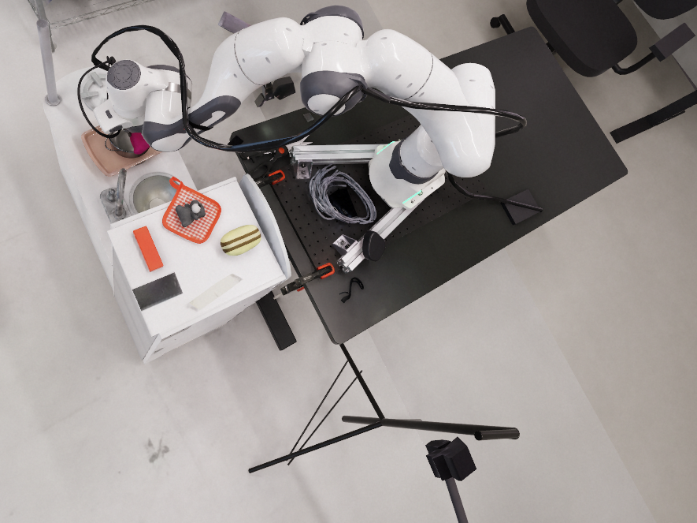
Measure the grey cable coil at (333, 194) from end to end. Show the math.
Real size: about 17.9 cm
Endpoints: (314, 175), (362, 223)
Apparent size = sqrt((362 - 314)^2 + (223 - 175)^2) = 68 px
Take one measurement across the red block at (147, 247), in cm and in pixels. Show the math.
Real size: about 9.3 cm
Endpoints: (139, 228), (157, 269)
Apparent size = sqrt((157 - 139)^2 + (269 - 228)^2) = 45 px
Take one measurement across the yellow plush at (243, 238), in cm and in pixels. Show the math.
Real size: about 8.6 cm
Endpoints: (222, 249), (259, 231)
Apparent size = sqrt((259 - 222)^2 + (249 - 231)^2) = 41 px
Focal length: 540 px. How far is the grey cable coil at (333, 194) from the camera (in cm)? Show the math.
Distance from the camera = focal length * real size / apparent size = 540 * 17.9 / 68 = 142.1 cm
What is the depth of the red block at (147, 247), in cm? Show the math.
Distance from the camera = focal length * real size / apparent size = 540 * 9.3 / 45 = 111.6 cm
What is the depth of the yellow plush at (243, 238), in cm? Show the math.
Distance from the camera = focal length * real size / apparent size = 540 * 8.6 / 41 = 113.3 cm
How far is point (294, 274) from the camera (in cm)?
205.0
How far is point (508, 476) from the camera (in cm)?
204.4
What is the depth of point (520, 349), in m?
2.257
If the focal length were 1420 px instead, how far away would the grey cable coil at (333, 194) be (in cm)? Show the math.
Distance from the camera = focal length * real size / apparent size = 1420 * 17.9 / 68 = 373.8 cm
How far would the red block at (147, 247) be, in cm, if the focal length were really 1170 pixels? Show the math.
Distance from the camera = focal length * real size / apparent size = 1170 * 9.3 / 45 = 241.8 cm
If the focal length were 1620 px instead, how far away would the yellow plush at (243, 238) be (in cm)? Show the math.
Distance from the camera = focal length * real size / apparent size = 1620 * 8.6 / 41 = 339.8 cm
